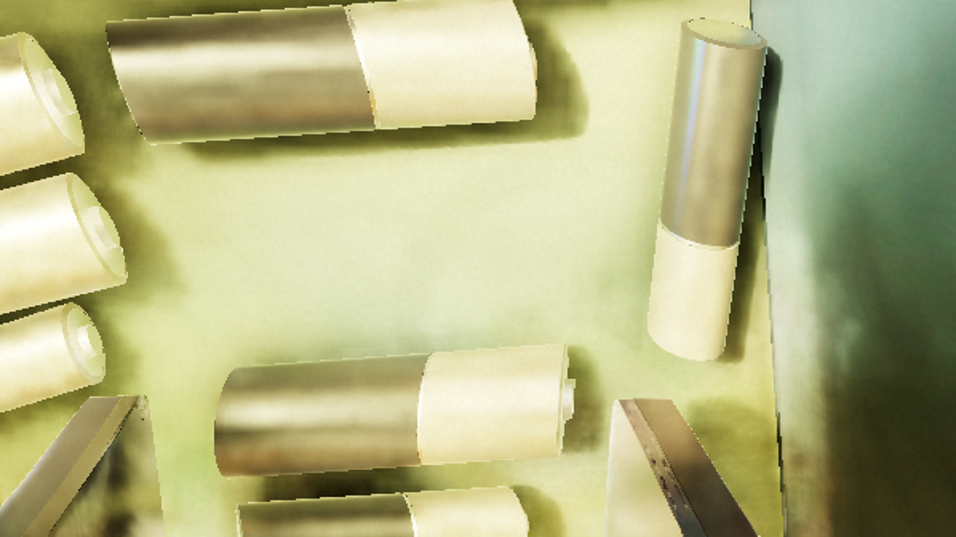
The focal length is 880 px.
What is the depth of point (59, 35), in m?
0.115
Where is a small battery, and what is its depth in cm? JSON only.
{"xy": [718, 98], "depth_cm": 10.7}
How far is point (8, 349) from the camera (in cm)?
11.9
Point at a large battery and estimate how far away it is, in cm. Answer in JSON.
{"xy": [435, 419], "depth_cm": 11.7}
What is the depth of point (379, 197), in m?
0.121
